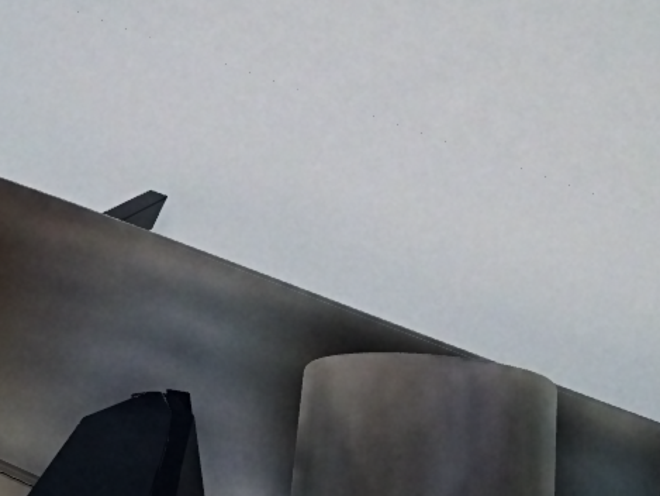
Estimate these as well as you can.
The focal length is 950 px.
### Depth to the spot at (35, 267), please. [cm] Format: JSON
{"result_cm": 13.2}

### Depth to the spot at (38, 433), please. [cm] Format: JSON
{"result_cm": 12.5}

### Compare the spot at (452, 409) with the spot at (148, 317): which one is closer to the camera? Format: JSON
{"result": "spot at (452, 409)"}

